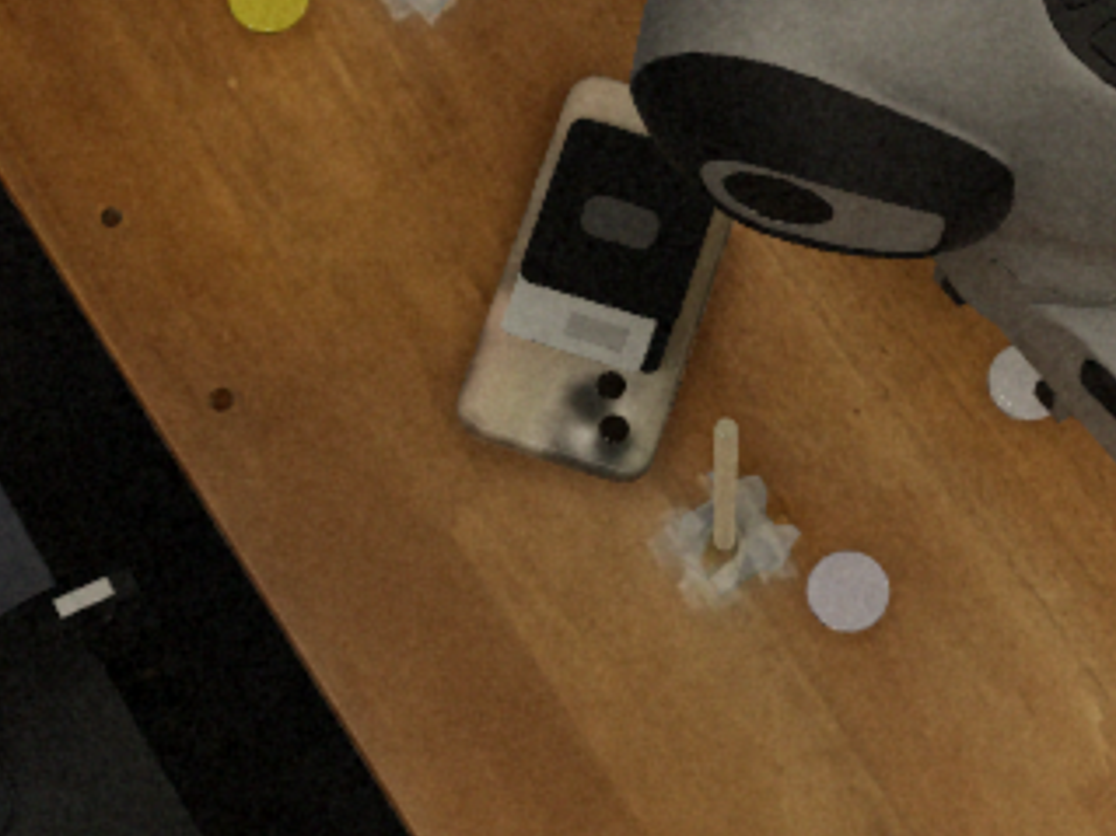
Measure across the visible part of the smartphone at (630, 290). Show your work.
Real size ≈ 7.3 cm
Endpoints: (511, 247), (702, 316)
Size in pixels = sqrt((702 - 511)^2 + (316 - 247)^2) = 203 px
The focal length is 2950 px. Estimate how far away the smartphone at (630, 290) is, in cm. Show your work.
Distance from the camera = focal length * real size / size in pixels = 2950 * 7.3 / 203 = 106.1 cm
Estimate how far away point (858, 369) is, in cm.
107.4
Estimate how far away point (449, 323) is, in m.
1.06
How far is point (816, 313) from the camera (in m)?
1.08
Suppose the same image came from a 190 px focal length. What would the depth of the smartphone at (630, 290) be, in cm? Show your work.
Distance from the camera = focal length * real size / size in pixels = 190 * 7.3 / 203 = 6.8 cm
